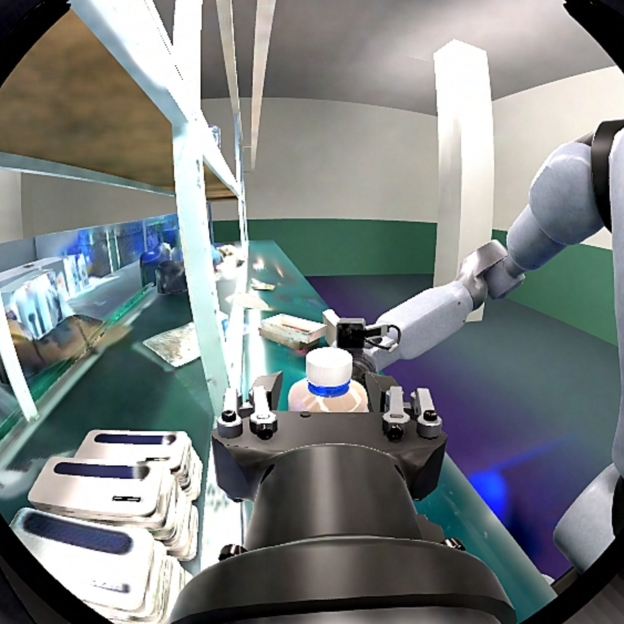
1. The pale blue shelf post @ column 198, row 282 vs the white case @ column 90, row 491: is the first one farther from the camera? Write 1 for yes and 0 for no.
1
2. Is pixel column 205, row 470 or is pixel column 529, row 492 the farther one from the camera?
Pixel column 529, row 492
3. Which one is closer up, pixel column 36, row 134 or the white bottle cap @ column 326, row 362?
The white bottle cap @ column 326, row 362
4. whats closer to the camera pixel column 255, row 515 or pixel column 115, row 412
Pixel column 255, row 515
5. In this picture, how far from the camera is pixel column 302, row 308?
~119.6 centimeters
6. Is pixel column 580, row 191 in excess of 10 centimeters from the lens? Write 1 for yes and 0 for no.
1
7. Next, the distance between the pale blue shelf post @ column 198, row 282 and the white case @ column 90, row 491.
~32.1 centimeters
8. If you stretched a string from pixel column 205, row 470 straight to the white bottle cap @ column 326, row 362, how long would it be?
~30.9 centimeters
